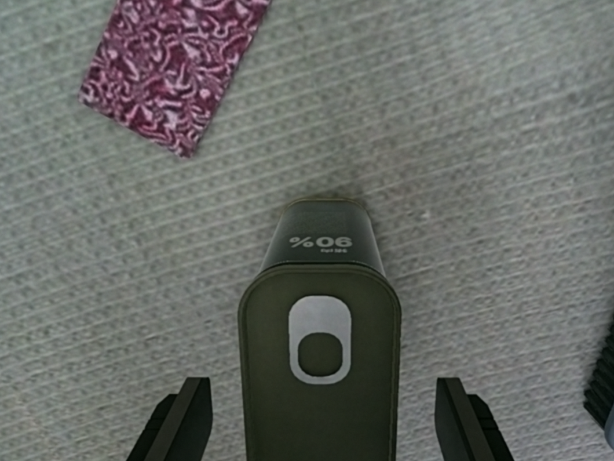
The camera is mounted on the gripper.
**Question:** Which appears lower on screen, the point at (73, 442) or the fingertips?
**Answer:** The point at (73, 442).

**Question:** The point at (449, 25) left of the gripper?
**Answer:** No.

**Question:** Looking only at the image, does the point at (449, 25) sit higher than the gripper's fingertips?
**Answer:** Yes.

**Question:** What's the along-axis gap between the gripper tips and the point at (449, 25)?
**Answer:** 81 mm.

